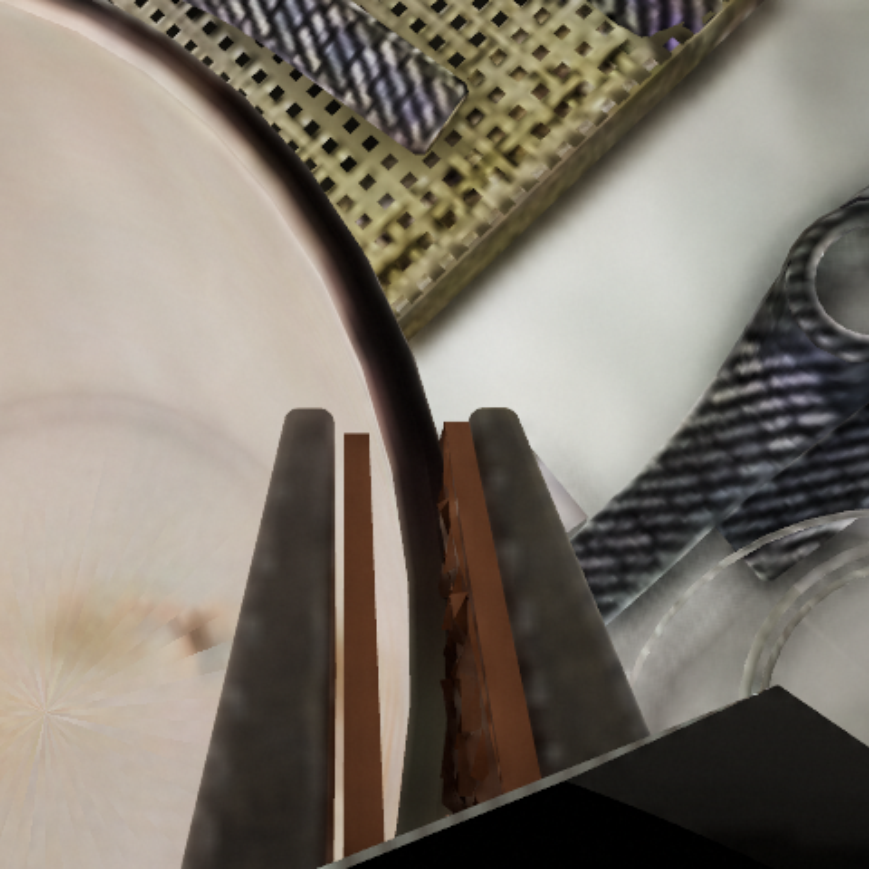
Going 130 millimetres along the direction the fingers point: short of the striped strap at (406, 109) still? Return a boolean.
True

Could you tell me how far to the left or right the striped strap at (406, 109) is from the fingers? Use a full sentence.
The side offset from the fingertips to the striped strap at (406, 109) works out to 10 millimetres to the right.

